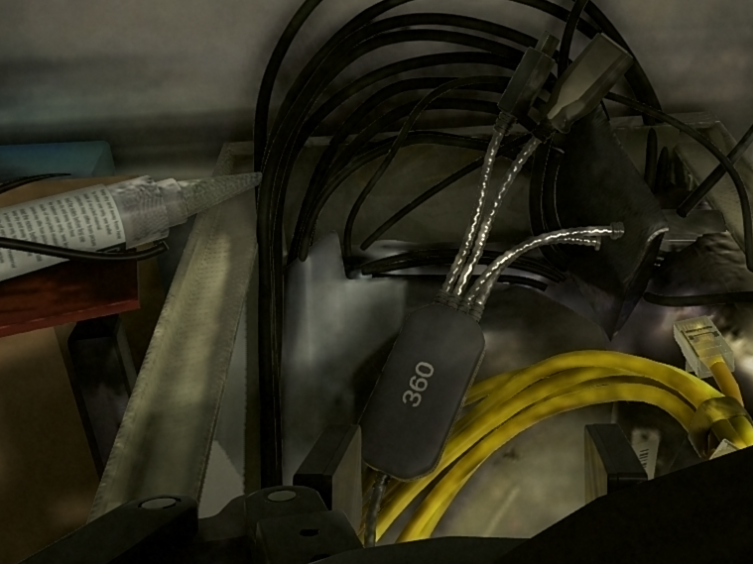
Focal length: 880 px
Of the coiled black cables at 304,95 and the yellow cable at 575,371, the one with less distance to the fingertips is the yellow cable.
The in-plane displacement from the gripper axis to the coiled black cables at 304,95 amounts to 6.3 cm left and 9.2 cm up.
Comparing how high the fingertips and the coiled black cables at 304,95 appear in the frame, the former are lower.
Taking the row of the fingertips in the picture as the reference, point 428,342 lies above it.
